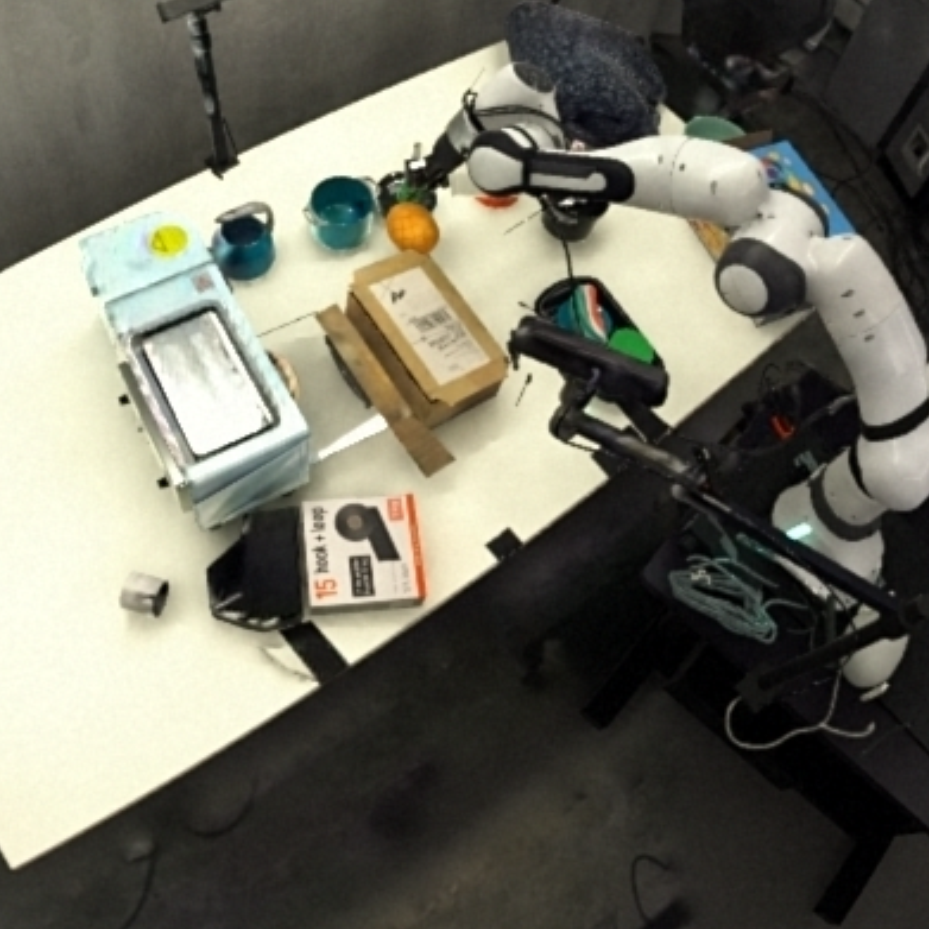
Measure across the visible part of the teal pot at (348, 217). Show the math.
Real size ≈ 13.9 cm
Edges: (329, 248), (347, 176)
Size in the image = √((347 − 329)² + (248 − 176)²) = 74 px
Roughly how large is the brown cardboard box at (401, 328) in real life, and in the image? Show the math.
Real size ≈ 28.5 cm
Edges: (357, 268), (464, 413)
Size in the image = √((464 − 357)² + (413 − 268)²) = 180 px
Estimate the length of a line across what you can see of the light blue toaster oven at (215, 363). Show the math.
Real size ≈ 48.1 cm
Edges: (128, 221), (294, 490)
Size in the image = √((294 − 128)² + (490 − 221)²) = 316 px
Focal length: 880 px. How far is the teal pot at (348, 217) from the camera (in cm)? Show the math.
Depth = focal length × real size ÷ size in the image = 880 × 13.9 ÷ 74 = 165.3 cm
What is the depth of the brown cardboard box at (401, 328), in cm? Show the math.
Depth = focal length × real size ÷ size in the image = 880 × 28.5 ÷ 180 = 139.3 cm
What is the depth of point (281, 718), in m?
1.865
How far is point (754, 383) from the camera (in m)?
2.378
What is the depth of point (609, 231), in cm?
163.7
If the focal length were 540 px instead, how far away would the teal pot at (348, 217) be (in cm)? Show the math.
Depth = focal length × real size ÷ size in the image = 540 × 13.9 ÷ 74 = 101.4 cm
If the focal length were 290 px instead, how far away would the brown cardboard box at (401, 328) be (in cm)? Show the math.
Depth = focal length × real size ÷ size in the image = 290 × 28.5 ÷ 180 = 45.9 cm
